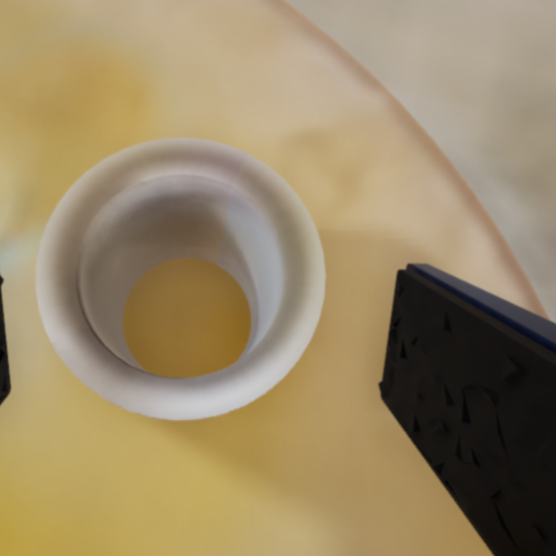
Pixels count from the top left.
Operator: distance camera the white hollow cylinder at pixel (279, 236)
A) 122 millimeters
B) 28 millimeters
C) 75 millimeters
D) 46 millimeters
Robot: C)
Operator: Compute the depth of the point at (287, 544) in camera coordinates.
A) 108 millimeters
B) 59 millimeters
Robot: A)
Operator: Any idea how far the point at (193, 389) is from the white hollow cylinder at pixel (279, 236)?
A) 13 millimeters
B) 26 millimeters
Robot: B)
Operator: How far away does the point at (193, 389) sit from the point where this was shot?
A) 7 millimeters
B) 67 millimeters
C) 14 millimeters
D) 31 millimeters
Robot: B)
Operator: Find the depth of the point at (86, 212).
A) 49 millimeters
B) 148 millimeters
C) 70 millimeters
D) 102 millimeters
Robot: C)
